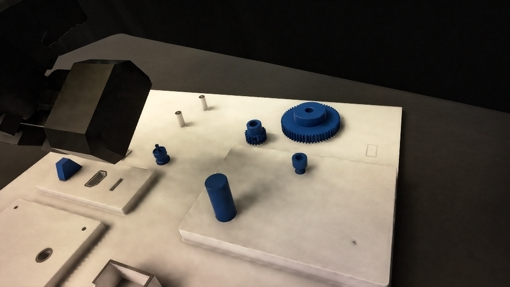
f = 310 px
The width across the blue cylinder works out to 1.6 cm.
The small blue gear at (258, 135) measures 2.2 cm across.
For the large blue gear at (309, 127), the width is 6.1 cm.
